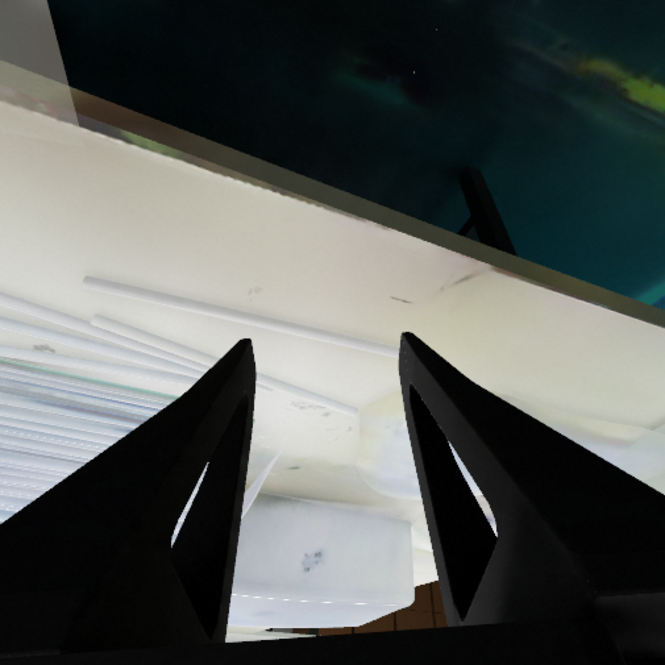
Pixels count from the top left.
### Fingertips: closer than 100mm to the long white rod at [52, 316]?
no

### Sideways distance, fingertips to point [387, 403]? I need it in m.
Estimate: 0.049m right.

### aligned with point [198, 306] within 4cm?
no

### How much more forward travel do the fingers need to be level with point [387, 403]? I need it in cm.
It's 12.4cm.

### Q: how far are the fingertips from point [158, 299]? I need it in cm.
Around 16.0cm to point [158, 299].

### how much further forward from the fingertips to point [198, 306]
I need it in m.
0.112m or so.

